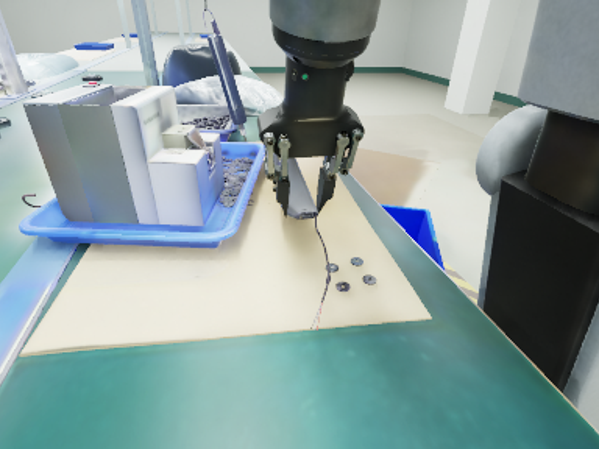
Comparing the blue tray near column 114, row 233 with the spot at column 426, row 424, the object at greater depth is the blue tray near column 114, row 233.
The spot at column 532, row 226 appears at a camera distance of 43.6 cm.
The range from the camera to the spot at column 195, row 158 is 42.6 cm.
The distance from the camera to the spot at column 440, row 289 exceeds that to the spot at column 150, row 431 by 13.1 cm.
The real-world distance between the blue tray near column 114, row 233 and the spot at column 426, row 424 is approximately 34.7 cm.
The scene depth at the spot at column 77, row 225 is 45.4 cm.
The vector from the spot at column 195, row 158 to the spot at column 440, row 289 has a length of 31.5 cm.
Measured from the camera, the spot at column 517, row 197 is 44.8 cm away.
